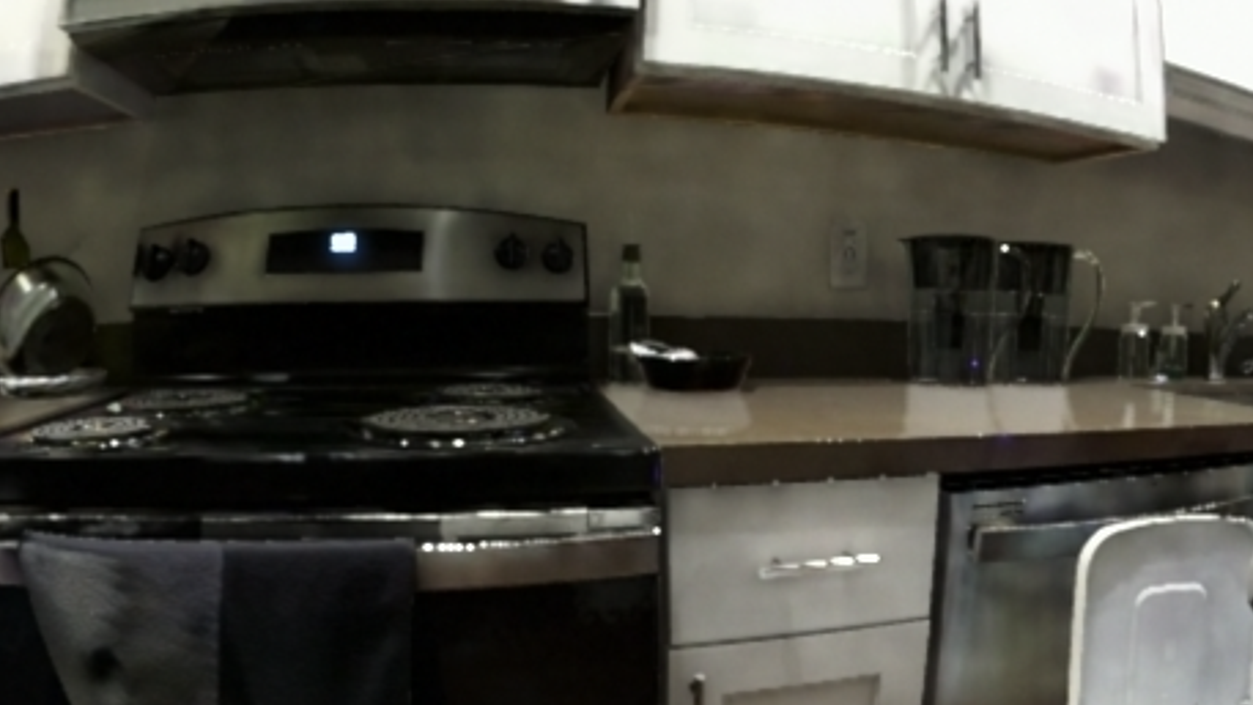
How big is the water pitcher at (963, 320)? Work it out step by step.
True size ≈ 25.7 cm
Edges: (963, 233), (963, 386)
Size in pixels = 386 - 233 = 153 px
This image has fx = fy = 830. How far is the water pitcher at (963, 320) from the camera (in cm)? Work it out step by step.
Depth = focal length × true size / size in pixels = 830 × 25.7 / 153 = 139.4 cm
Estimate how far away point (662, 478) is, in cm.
73.9
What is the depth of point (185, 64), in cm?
94.2
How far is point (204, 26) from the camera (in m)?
0.82
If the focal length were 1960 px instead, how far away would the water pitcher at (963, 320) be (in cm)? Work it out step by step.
Depth = focal length × true size / size in pixels = 1960 × 25.7 / 153 = 329.2 cm
